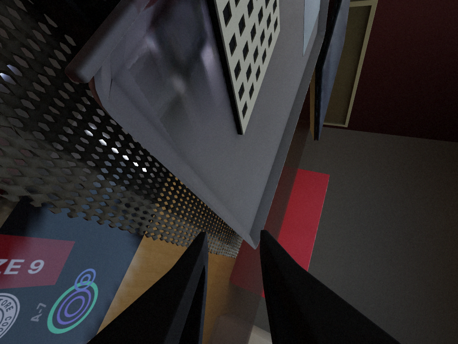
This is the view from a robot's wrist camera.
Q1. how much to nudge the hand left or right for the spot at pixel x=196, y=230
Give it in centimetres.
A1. 2.6 cm left

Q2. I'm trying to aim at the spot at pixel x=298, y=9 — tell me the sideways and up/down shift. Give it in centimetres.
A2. 6.8 cm right, 11.8 cm up

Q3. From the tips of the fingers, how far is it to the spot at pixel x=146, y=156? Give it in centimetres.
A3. 5.9 cm

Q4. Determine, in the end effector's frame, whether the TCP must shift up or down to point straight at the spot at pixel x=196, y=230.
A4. down

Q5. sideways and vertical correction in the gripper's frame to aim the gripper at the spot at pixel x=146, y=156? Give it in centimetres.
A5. 4.2 cm left, 3.7 cm up

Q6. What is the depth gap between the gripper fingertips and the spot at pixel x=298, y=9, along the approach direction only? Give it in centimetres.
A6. 19.5 cm

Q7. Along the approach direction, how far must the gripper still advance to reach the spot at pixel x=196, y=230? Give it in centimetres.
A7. 4.7 cm

